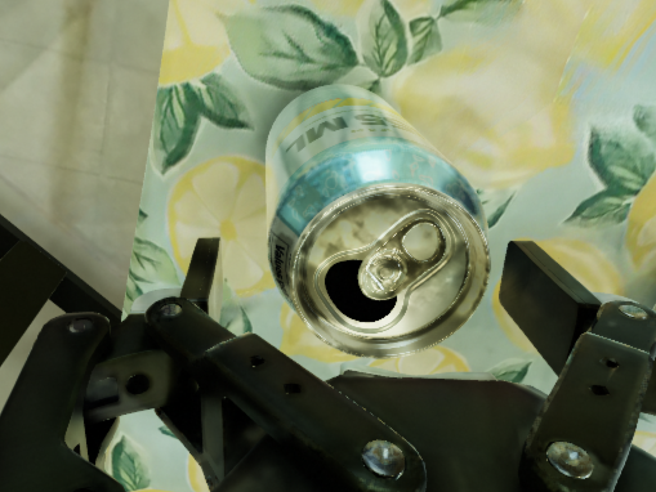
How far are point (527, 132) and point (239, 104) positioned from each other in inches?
5.45

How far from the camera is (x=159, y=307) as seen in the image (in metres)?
0.112

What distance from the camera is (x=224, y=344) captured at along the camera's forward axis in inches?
3.77

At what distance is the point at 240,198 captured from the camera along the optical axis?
10.23 inches

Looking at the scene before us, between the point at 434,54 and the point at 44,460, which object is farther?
the point at 434,54

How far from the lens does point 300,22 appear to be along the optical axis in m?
0.224

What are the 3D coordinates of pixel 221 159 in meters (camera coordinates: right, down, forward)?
(-0.054, -0.043, 0.248)

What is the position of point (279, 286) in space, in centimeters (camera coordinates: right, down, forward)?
(-1.6, 1.2, 16.0)

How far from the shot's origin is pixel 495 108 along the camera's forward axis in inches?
9.99

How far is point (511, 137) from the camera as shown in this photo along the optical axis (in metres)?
0.261

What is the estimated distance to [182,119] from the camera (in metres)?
0.237

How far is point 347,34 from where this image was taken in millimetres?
229

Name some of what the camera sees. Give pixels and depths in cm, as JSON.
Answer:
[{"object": "soda can", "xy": [371, 204], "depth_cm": 14.1}]

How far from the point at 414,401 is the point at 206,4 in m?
0.191

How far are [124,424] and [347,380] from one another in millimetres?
269

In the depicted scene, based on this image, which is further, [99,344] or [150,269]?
[150,269]

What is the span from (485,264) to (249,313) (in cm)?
17.0
